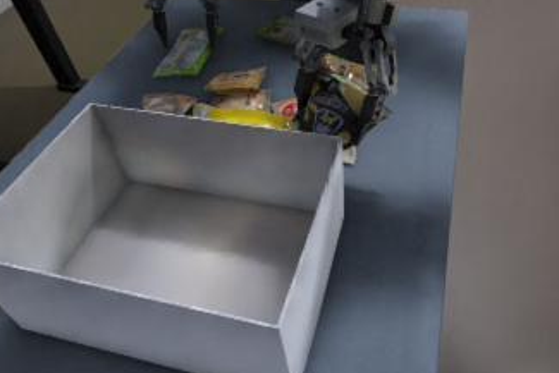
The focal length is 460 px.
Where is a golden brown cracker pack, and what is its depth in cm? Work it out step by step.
Location: (238, 85)
Edge pixels: (203, 88), (261, 78)
Size in the image = √((261 - 203)² + (88 - 78)²) = 59 px
True size ≈ 8.8 cm
Depth = focal length · true size / size in the image = 460 · 8.8 / 59 = 68.6 cm
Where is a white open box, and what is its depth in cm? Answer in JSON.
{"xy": [210, 286], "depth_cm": 48.3}
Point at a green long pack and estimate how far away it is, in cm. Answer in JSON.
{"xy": [190, 50], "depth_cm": 78.4}
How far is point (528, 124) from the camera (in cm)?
149.4
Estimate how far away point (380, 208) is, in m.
0.544
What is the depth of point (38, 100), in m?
1.756
